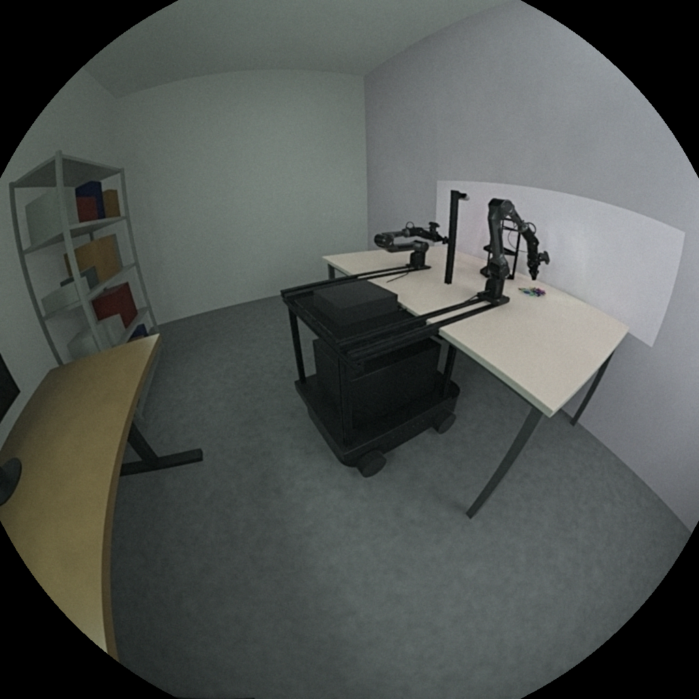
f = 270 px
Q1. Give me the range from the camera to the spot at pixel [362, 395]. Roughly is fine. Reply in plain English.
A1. The depth of the spot at pixel [362, 395] is 43 in.

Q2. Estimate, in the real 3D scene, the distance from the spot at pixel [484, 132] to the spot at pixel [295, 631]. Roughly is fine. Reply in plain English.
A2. As the crow flies, the spot at pixel [484, 132] to the spot at pixel [295, 631] is 118 in.

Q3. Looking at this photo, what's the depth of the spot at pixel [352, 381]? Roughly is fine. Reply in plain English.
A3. The spot at pixel [352, 381] lies at roughly 40 in from the camera.

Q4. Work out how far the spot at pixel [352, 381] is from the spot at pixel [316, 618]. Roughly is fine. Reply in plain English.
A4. In the real scene, the spot at pixel [352, 381] and the spot at pixel [316, 618] are separated by 38 in, point to point.

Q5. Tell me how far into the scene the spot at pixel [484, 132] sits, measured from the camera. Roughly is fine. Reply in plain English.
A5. The spot at pixel [484, 132] has a depth from the camera of 53 in.

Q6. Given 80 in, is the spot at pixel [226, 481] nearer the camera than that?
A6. Yes.

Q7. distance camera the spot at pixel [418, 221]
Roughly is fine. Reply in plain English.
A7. The spot at pixel [418, 221] lies at roughly 96 in from the camera.

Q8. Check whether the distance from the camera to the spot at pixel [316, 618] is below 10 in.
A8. No.

